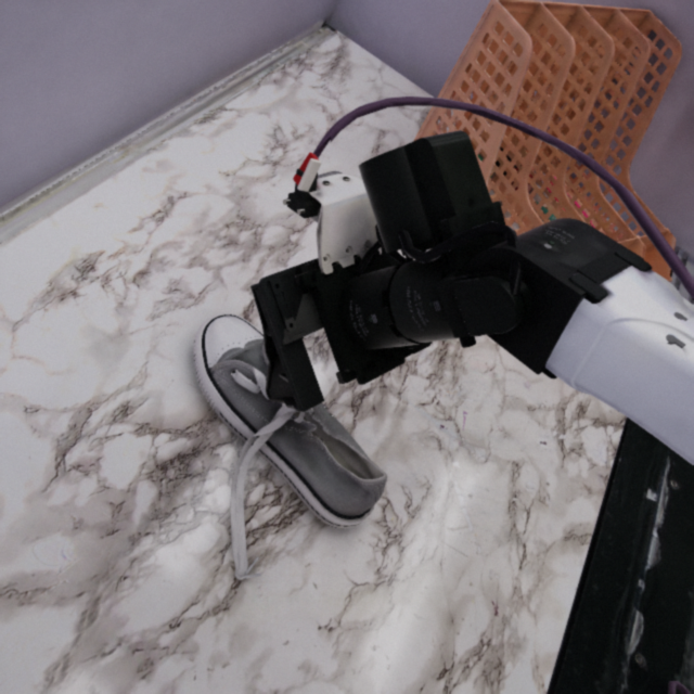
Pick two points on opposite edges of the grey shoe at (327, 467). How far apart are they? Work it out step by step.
Actual span ≈ 7.7 cm
Opposite edges: (297, 495), (356, 441)
Span in pixels = √((356 - 297)² + (495 - 441)²) = 80 px
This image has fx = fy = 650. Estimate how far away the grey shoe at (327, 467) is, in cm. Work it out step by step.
Depth = focal length × actual span / span in pixels = 650 × 7.7 / 80 = 62.6 cm
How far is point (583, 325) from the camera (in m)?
0.322
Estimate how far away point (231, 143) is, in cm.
88.2
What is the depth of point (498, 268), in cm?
34.6
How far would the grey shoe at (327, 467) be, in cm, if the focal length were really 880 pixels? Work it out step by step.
Depth = focal length × actual span / span in pixels = 880 × 7.7 / 80 = 84.7 cm
